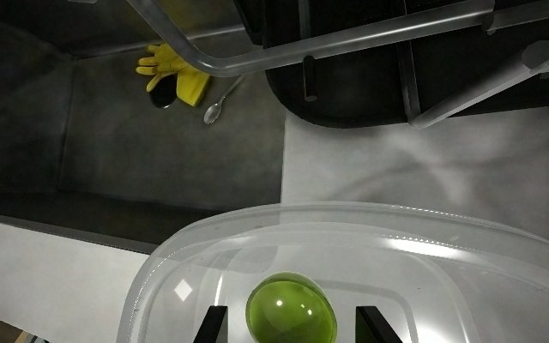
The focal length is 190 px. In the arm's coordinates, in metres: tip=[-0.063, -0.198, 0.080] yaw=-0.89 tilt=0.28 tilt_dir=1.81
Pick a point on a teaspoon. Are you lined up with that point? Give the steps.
Teaspoon: at (209, 115)
Spot straight below the gripper: (300, 288)
Error right in the picture ≈ -0.226 m
Error up in the picture ≈ 0.217 m
Picture right, in the arm's axes = (cos(yaw), sin(yaw)) = (cos(-0.89), sin(-0.89)) = (0.629, -0.777)
Picture up, in the arm's axes = (-sin(yaw), cos(yaw)) = (0.777, 0.629)
Move = error right × picture right + error up × picture up = -0.226 × (0.629, -0.777) + 0.217 × (0.777, 0.629) = (0.026, 0.312) m
Target = tip + move = (-0.063, -0.198) + (0.026, 0.312) = (-0.037, 0.114) m
Length of the move = √(0.026² + 0.312²) = 0.313 m
Lined up (within 0.02 m)? 0.313 ≥ 0.02, so no
